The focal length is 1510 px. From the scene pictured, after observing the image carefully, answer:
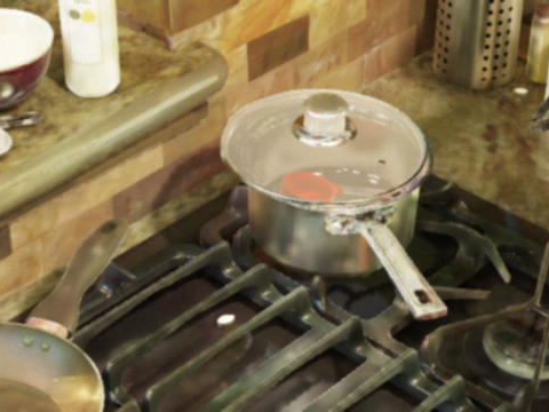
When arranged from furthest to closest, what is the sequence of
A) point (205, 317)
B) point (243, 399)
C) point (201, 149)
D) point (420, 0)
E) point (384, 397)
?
point (420, 0) > point (201, 149) > point (205, 317) > point (384, 397) > point (243, 399)

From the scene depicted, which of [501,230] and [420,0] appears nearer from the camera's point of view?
[501,230]

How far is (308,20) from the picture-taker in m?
1.657

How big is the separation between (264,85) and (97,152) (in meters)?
0.299

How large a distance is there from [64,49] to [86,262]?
224mm

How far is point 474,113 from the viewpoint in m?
1.756

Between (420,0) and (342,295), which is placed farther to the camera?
(420,0)

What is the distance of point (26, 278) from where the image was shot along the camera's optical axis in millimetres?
1479

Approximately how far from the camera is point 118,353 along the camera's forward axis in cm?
139.6

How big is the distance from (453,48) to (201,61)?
40.1 cm

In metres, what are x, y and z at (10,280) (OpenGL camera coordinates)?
(-0.255, -0.072, -1.463)

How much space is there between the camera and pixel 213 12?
1.536 meters

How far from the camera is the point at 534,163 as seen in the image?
5.486 ft

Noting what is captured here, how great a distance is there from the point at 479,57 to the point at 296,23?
255 millimetres

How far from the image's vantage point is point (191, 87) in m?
1.475

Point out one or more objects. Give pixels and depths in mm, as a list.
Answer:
- white bottle (95, 48): 1409 mm
- stove grate (399, 372): 1315 mm

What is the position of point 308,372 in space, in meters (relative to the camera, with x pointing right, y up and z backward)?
(0.031, -0.152, -1.378)

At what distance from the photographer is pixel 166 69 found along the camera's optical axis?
1489 mm
